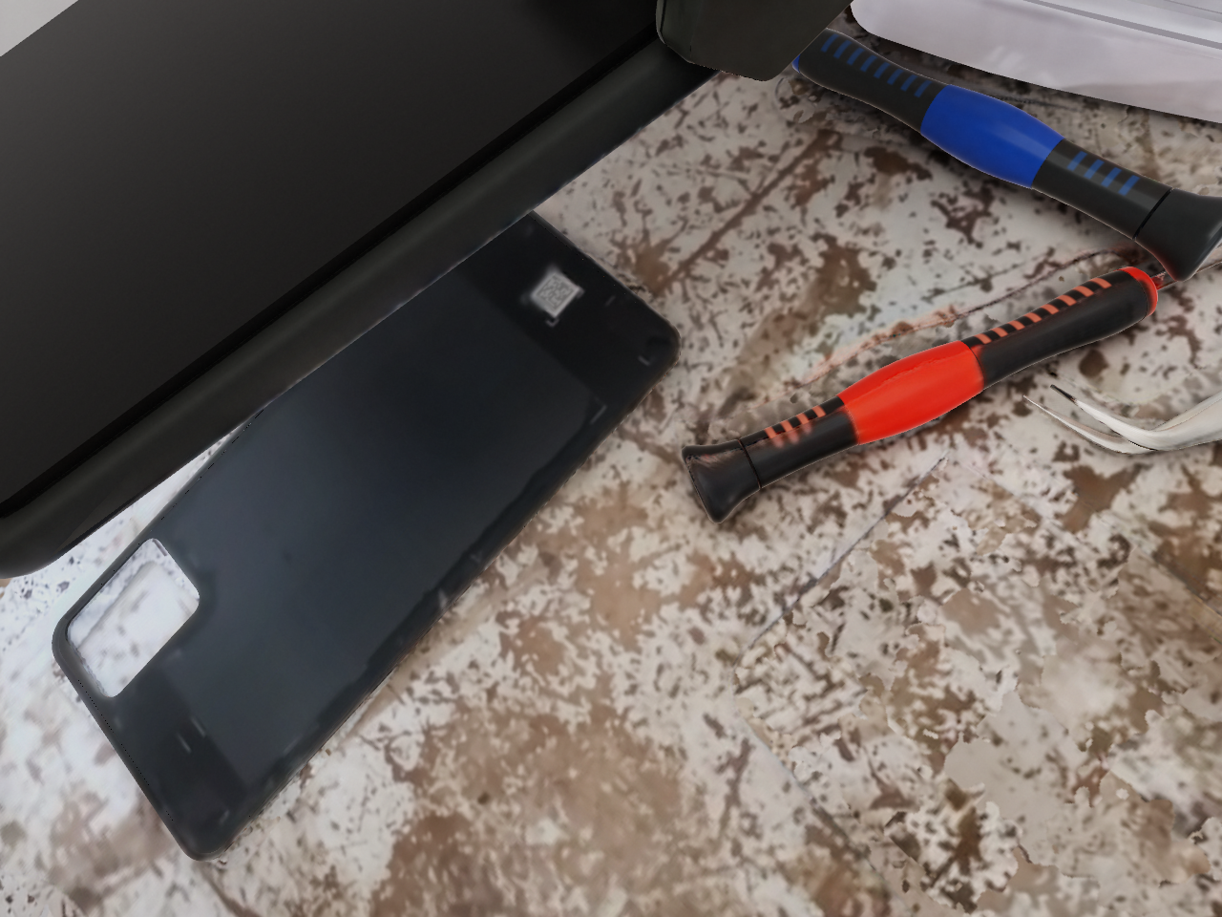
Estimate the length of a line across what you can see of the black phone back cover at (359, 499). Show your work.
Actual size ≈ 15.6 cm
Edges: (121, 758), (587, 254)
Apparent size = √((587 − 121)² + (758 − 254)²) = 686 px
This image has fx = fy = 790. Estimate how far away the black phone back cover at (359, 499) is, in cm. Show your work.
Depth = focal length × actual size / apparent size = 790 × 15.6 / 686 = 18.0 cm
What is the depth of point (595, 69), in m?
0.073
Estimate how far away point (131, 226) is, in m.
0.081
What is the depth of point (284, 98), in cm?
8.3
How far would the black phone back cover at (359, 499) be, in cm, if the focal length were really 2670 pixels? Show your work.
Depth = focal length × actual size / apparent size = 2670 × 15.6 / 686 = 60.7 cm
